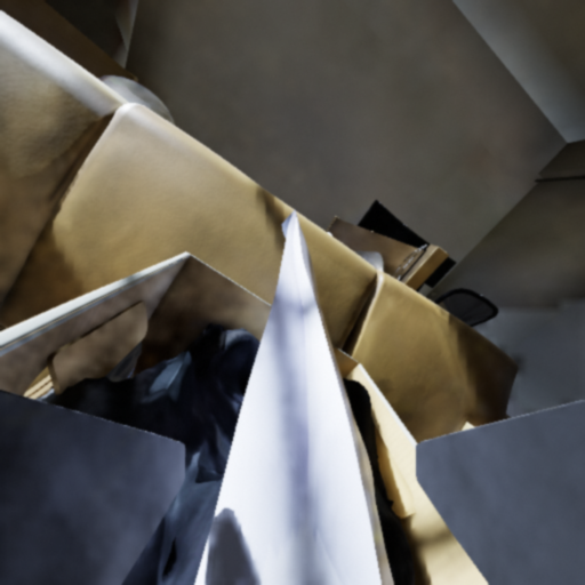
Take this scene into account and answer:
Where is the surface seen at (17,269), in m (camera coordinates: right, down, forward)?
(-0.431, -0.037, 0.311)

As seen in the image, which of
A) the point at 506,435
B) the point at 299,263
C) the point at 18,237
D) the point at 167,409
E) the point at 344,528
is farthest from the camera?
the point at 18,237

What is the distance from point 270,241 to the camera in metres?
0.381

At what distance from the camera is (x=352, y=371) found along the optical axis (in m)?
0.416

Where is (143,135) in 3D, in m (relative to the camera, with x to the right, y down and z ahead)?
(-0.246, -0.260, 0.328)

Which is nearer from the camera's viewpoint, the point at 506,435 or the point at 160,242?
the point at 506,435

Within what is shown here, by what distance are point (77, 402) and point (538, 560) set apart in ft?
0.597

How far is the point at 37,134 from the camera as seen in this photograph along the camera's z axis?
0.964ft

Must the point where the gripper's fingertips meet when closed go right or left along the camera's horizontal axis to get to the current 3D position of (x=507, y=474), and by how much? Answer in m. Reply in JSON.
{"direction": "right", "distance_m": 0.037}

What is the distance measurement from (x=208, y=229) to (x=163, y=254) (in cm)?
8.6

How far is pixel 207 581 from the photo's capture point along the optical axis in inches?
2.36

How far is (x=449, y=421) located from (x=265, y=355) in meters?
0.657

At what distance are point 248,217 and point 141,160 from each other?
190 mm

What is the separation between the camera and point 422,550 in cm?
21.3

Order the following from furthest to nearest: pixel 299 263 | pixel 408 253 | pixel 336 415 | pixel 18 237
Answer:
pixel 408 253 → pixel 18 237 → pixel 299 263 → pixel 336 415

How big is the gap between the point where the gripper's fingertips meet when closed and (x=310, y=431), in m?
0.030

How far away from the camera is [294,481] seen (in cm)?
7.8

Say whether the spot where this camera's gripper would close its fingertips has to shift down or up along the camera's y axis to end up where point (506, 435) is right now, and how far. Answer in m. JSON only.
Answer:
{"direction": "up", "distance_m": 0.027}

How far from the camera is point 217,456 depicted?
168 millimetres

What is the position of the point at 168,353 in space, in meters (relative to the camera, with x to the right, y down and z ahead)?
(-0.212, 0.105, 0.339)

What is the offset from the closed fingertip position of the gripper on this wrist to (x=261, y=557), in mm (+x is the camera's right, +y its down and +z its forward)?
(-13, 31, 0)

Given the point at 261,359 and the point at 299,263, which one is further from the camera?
the point at 299,263

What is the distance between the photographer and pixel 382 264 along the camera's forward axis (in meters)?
0.907

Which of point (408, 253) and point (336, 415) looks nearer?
point (336, 415)

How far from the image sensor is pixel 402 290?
47.7 centimetres

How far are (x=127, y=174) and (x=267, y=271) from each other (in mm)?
275

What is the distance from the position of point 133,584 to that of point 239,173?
46.4 cm
